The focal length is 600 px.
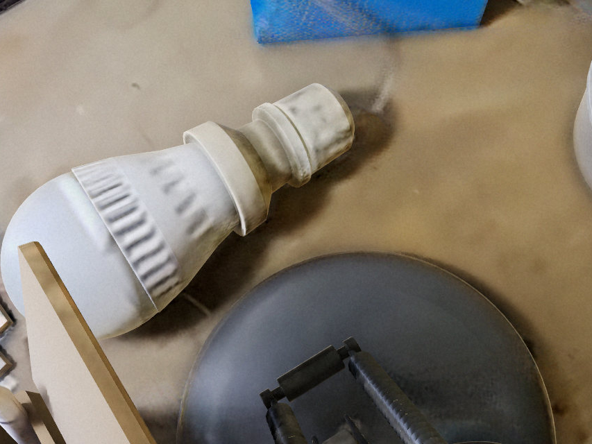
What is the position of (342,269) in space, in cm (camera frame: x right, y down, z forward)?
(2.0, 2.1, 26.5)

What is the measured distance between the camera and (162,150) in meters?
0.26

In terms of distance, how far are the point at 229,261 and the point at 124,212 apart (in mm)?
71

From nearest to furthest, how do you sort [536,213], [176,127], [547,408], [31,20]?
[547,408], [536,213], [176,127], [31,20]

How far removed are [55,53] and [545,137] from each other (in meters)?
0.26

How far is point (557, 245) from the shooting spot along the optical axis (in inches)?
11.13

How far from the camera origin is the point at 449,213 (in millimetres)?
290

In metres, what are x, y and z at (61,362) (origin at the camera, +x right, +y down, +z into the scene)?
(-0.048, 0.029, 0.122)

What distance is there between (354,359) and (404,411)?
0.103ft

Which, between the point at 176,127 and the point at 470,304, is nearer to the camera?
the point at 470,304

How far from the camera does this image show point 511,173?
0.29 m

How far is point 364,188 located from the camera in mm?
296

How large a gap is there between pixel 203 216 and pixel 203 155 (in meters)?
0.03

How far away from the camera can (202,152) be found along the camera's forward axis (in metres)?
0.26

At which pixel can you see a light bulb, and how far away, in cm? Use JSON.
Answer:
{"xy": [109, 222], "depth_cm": 22.5}

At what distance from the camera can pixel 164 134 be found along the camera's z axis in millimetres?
310

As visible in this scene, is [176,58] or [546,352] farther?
[176,58]

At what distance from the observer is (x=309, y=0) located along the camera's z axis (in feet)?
0.97

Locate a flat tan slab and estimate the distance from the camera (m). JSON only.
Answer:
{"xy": [87, 378], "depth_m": 0.107}
